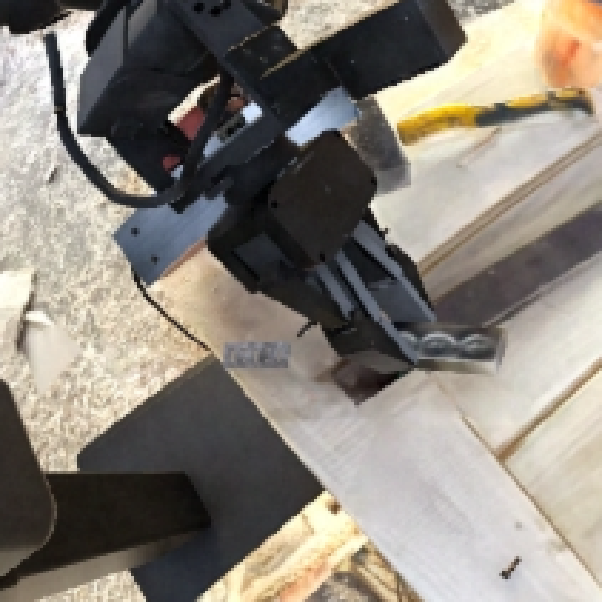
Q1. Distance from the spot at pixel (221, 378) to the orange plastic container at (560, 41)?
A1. 98.4 cm.

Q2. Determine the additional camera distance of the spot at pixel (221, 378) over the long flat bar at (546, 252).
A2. 72.4 cm.

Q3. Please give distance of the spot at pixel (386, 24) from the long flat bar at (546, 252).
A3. 39.4 cm.

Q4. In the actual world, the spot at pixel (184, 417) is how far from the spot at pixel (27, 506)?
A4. 85.8 cm.

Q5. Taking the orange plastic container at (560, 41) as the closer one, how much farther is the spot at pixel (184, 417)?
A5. 72.4 cm.

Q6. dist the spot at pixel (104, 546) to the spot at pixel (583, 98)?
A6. 86.9 cm.

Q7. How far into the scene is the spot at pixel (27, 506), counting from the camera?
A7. 35.7 cm.

